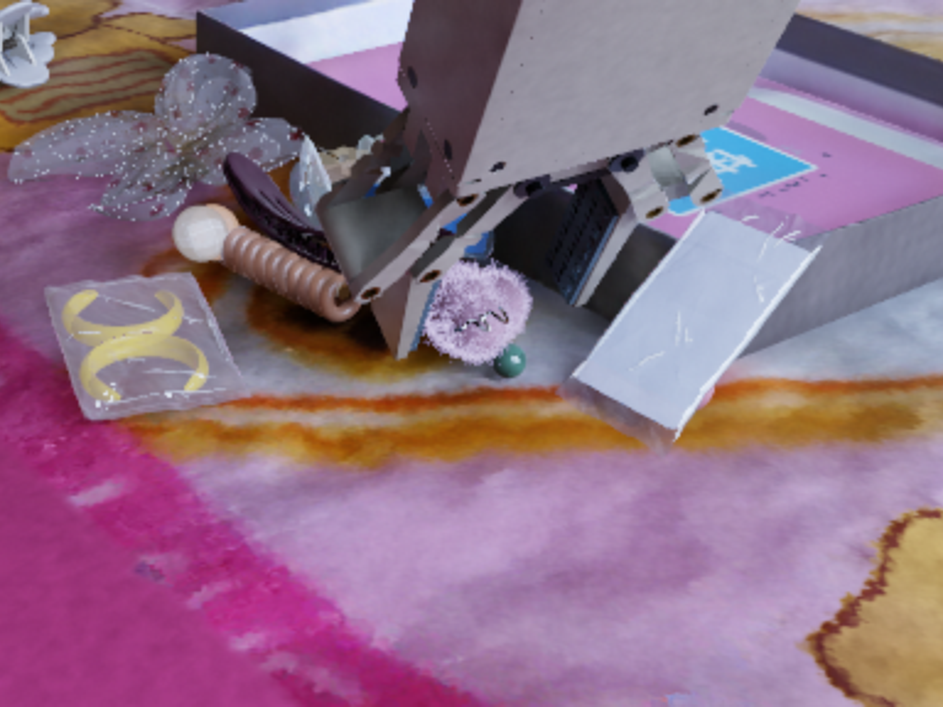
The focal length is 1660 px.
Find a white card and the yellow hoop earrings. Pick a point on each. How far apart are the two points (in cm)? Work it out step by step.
White card: pixel (713, 303), depth ≈ 51.1 cm
Yellow hoop earrings: pixel (106, 332), depth ≈ 53.9 cm
Offset in the image plane ≈ 19.1 cm
Depth offset = 53.9 − 51.1 = 2.8 cm
Straight-line distance = √(offset in the image plane² + depth offset²) = √(19.1² + 2.8²) = 19.3 cm
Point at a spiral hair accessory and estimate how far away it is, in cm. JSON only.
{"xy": [251, 258], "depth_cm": 58.9}
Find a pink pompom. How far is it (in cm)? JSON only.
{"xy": [472, 310], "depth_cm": 52.1}
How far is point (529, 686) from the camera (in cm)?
40.5
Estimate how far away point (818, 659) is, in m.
0.415
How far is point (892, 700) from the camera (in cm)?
40.2
